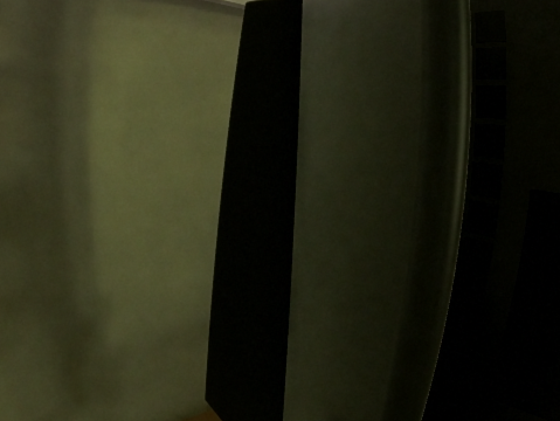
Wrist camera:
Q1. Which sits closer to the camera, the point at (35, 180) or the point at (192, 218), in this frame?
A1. point at (35, 180)

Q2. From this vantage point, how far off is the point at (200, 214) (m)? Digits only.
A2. 1.188

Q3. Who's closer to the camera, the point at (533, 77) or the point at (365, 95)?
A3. point at (365, 95)

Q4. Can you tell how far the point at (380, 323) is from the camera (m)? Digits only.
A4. 0.049

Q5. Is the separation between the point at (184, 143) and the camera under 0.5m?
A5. No

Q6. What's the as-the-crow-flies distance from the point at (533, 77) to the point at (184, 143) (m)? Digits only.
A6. 1.050

